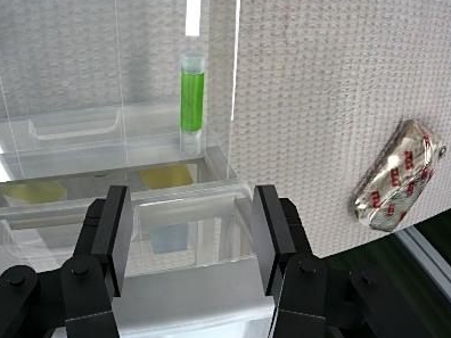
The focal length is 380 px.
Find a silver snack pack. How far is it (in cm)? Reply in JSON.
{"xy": [393, 186], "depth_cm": 41.4}
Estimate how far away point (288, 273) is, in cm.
9.8
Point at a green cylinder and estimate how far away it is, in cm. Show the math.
Location: (195, 115)
Opposite edges: (187, 157), (193, 52)
Apparent size = √((193 − 187)² + (157 − 52)²) = 105 px
Real size ≈ 7.1 cm
Depth = focal length × real size / apparent size = 380 × 7.1 / 105 = 25.7 cm
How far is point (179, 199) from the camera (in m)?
0.21
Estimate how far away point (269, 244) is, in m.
0.12
